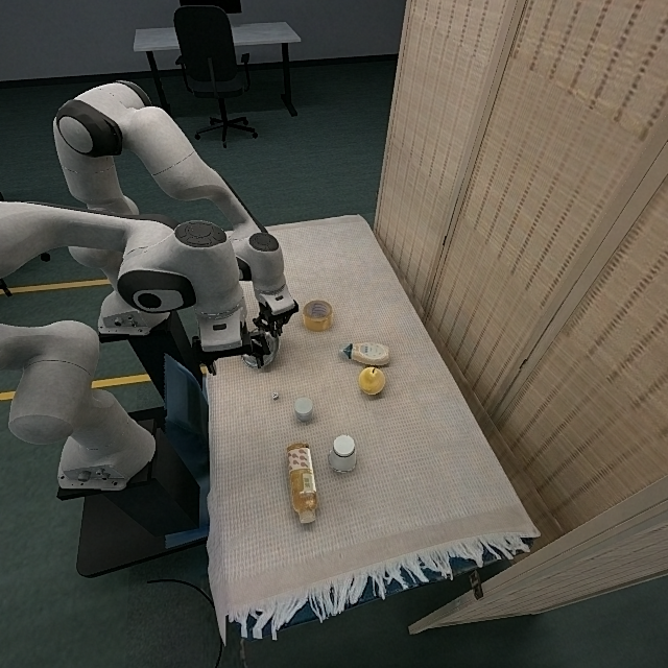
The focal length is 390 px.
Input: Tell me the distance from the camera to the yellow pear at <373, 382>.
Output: 109.4 cm
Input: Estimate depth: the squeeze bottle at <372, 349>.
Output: 120.3 cm
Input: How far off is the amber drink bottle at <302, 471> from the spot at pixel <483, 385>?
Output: 68.7 cm
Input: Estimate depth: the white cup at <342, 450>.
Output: 94.3 cm
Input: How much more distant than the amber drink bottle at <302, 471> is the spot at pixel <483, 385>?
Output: 35.4 cm
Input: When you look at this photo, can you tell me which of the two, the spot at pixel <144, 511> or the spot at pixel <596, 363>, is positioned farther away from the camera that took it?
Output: the spot at pixel <144, 511>
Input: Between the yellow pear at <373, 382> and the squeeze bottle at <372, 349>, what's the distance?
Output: 14.1 cm
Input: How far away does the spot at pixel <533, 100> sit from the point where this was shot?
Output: 84.2 cm
